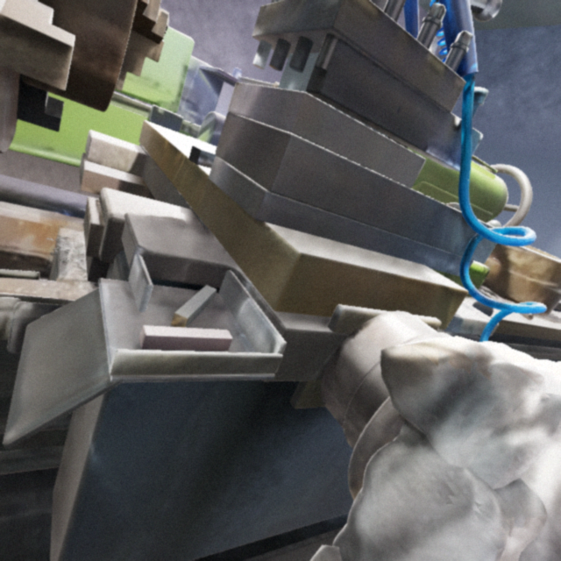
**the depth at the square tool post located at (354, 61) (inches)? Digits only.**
10.1

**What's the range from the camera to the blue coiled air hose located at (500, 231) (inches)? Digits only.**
15.4

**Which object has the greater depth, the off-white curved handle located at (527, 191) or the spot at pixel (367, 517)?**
off-white curved handle located at (527, 191)

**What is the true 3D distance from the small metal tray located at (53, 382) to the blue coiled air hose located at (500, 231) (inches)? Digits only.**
16.7

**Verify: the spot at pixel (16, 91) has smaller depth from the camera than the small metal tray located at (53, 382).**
no

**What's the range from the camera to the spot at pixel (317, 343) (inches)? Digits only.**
10.1

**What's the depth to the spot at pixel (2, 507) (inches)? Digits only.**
22.9

